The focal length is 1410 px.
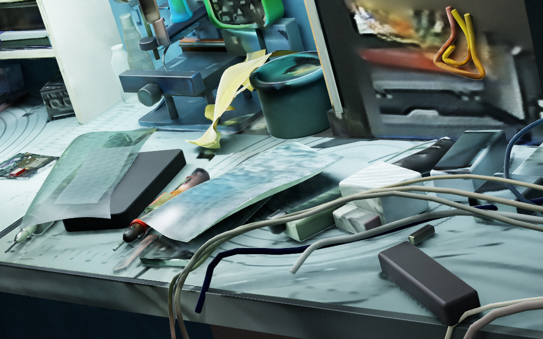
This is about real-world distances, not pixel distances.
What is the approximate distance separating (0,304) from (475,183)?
1.068 metres

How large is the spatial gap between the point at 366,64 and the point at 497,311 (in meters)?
0.388

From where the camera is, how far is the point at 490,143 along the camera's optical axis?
1.165m

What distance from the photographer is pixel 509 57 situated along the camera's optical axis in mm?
1181

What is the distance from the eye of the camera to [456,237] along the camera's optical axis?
109.4 centimetres

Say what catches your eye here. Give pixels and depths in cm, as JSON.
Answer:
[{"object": "bubble wrap pouch", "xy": [222, 189], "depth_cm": 122.4}, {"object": "yellow cloth", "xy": [227, 79], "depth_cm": 136.3}, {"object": "black rectangular block", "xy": [405, 271], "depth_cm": 102.4}]

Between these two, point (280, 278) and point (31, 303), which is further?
point (31, 303)

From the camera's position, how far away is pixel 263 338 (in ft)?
3.698

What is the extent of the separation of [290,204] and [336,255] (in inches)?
4.88

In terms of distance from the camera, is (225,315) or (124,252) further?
(124,252)

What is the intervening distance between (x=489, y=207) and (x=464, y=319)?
137 mm

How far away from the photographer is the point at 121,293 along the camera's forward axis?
119.1cm

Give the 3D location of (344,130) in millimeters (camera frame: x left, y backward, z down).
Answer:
(-69, -1337, -37)

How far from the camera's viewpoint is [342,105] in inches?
52.15

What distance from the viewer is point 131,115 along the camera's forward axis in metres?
1.559

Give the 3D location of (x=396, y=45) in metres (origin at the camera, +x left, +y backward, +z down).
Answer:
(-0.111, -1.250, -0.110)

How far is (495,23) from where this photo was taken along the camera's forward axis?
1.174m

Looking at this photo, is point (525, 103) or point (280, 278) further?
point (525, 103)
